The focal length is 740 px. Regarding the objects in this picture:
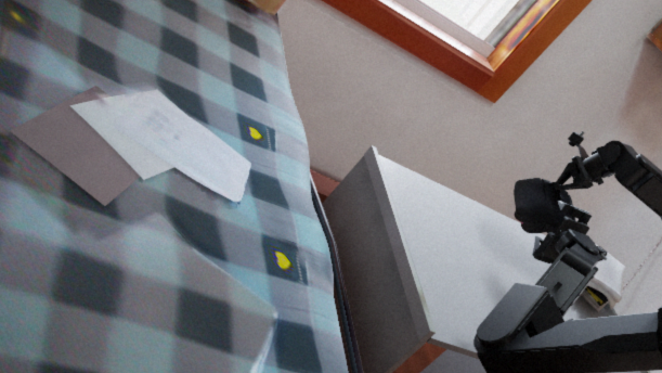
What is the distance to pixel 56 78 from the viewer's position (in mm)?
1494

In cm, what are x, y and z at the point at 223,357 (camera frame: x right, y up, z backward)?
(-17.8, -28.3, -123.3)

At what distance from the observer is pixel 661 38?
286.7 centimetres

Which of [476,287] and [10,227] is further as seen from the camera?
[476,287]

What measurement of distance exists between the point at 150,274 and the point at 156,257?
0.153ft

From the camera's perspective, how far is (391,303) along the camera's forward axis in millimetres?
1617

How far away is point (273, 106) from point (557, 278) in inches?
34.71

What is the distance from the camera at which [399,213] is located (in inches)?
70.41

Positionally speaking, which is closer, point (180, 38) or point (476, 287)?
point (476, 287)

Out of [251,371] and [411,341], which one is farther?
[411,341]

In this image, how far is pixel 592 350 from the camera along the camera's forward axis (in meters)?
1.280

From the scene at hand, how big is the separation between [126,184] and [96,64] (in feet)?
1.276

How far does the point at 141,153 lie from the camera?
4.830 ft

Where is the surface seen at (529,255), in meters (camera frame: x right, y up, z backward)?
(0.554, -0.192, -2.085)

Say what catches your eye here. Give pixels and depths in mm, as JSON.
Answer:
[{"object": "window", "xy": [391, 22], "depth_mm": 2631}, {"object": "brownish paper sheet", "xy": [61, 141], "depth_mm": 1354}]

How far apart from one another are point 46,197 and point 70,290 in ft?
0.622

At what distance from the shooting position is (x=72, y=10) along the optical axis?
5.609 ft

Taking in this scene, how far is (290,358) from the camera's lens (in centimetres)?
133.3
